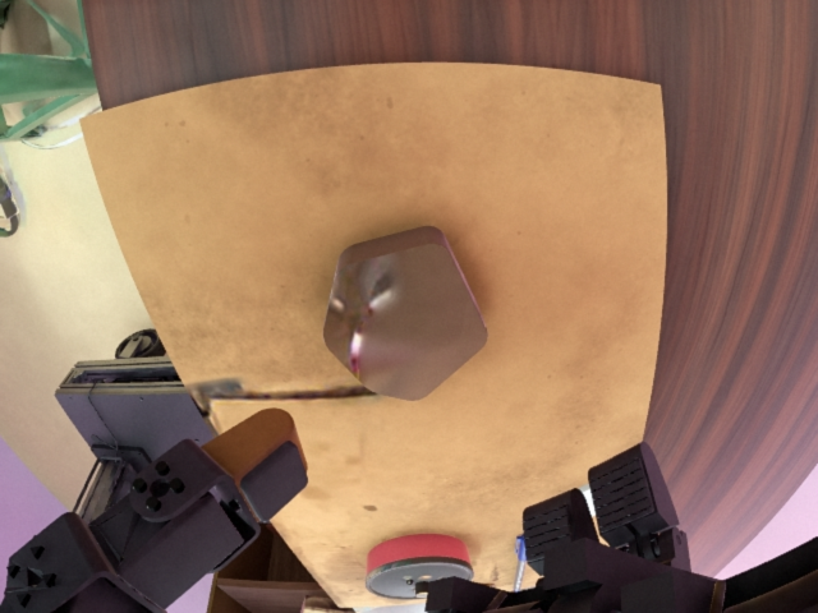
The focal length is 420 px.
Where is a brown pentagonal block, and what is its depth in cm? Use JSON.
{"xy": [390, 300], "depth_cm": 15.7}
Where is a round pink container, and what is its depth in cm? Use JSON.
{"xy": [396, 548], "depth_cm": 27.8}
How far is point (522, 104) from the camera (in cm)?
13.8
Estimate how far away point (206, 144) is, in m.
0.138
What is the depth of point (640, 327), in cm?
19.6
